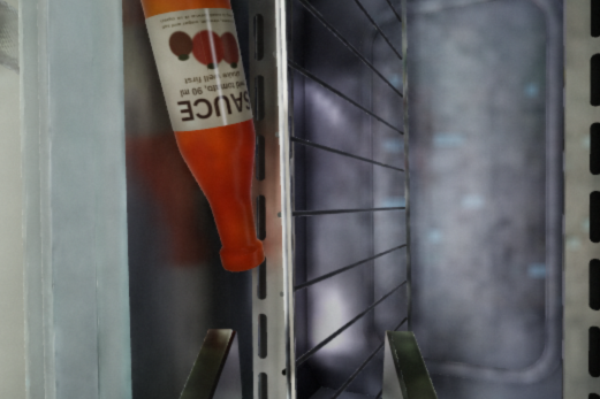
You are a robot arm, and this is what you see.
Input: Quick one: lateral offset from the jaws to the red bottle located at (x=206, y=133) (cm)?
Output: left: 3.7 cm
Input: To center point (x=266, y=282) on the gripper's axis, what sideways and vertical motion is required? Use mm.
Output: left: 22 mm; down: 13 mm
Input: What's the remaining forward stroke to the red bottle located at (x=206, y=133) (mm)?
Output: 53 mm
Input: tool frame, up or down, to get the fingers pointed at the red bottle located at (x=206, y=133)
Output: up
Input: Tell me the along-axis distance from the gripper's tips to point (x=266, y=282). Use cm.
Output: 7.1 cm
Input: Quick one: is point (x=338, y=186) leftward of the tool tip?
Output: no
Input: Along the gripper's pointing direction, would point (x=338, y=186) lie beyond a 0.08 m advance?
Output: yes
